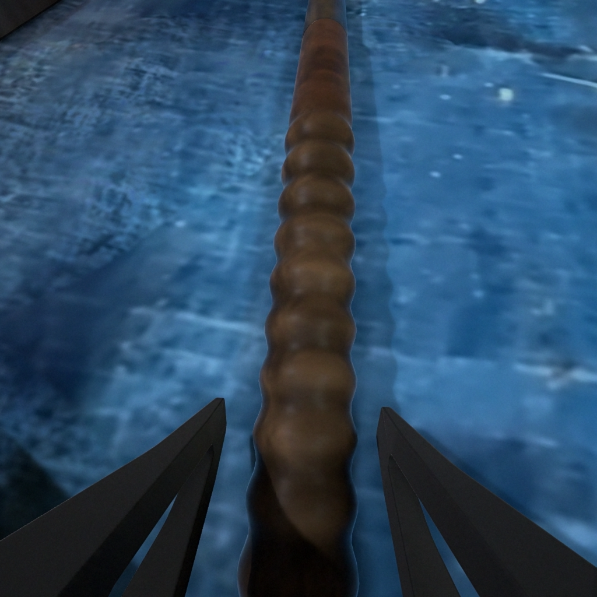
[request] Distance the end effector must still advance to come level with the surface at x=16, y=25? (in centimeters)
[reply] Something like 16.2 cm.
[request] How far from the tips of my gripper is the surface at x=302, y=63? (in centimeters)
[reply] Estimated at 16.7 cm.
[request] Quick one: lateral offset from the jaws to the surface at x=16, y=25? (in centimeters)
[reply] It comes to 18.9 cm to the left.
[request] Sideways, where's the surface at x=339, y=326 compared to the fingertips? (in centimeters)
[reply] Roughly 1.2 cm to the right for the surface at x=339, y=326.
[request] Does the hand have to go higher or lower in its camera image to point at the surface at x=16, y=25?
[reply] In the picture, up.
[request] What is the forward (approach-axis) distance from the jaw tips to the surface at x=339, y=326? (in centimeters)
[reply] That'd be 0.8 cm.
